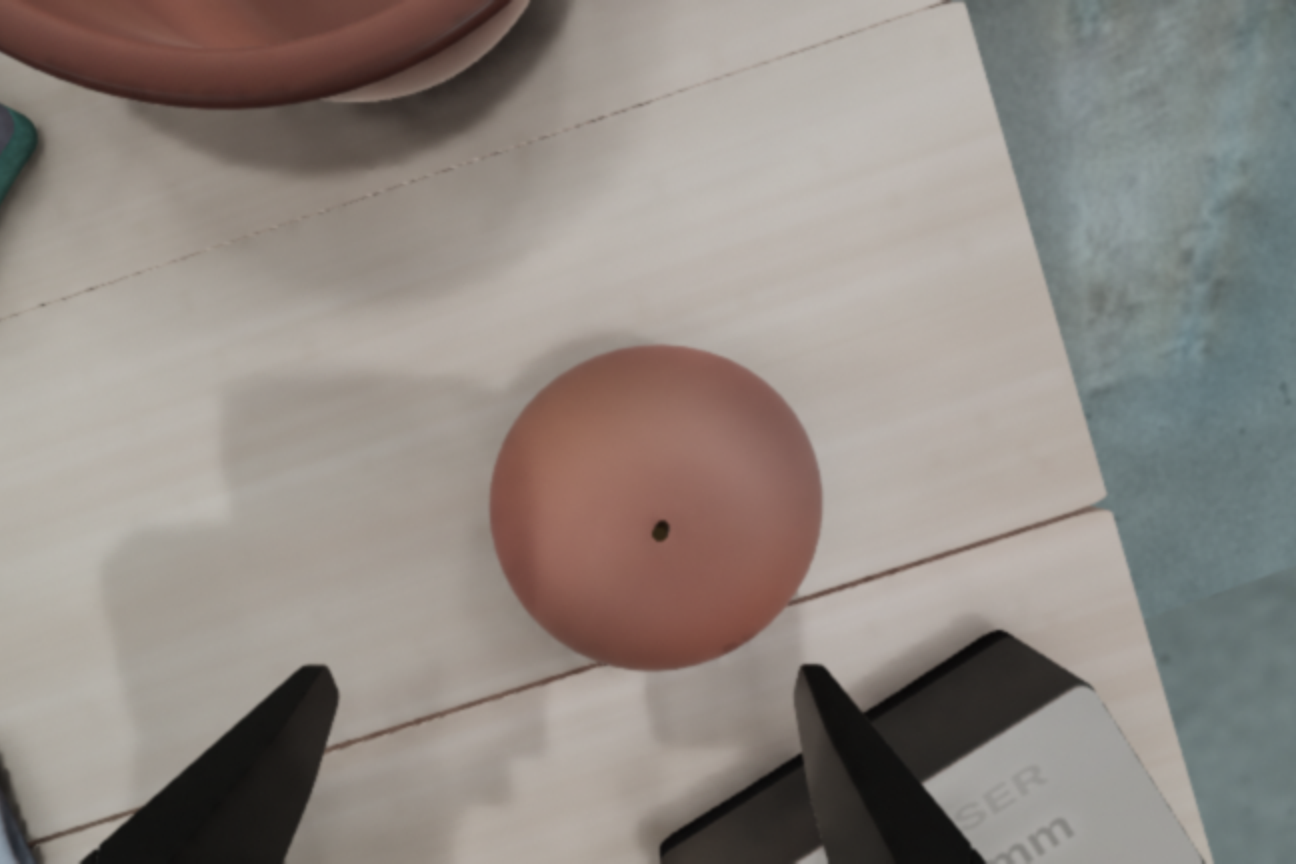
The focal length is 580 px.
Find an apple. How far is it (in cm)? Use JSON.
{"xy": [681, 499], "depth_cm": 10.3}
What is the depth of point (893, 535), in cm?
16.8
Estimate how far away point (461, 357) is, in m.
0.17
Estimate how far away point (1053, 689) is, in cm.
13.9
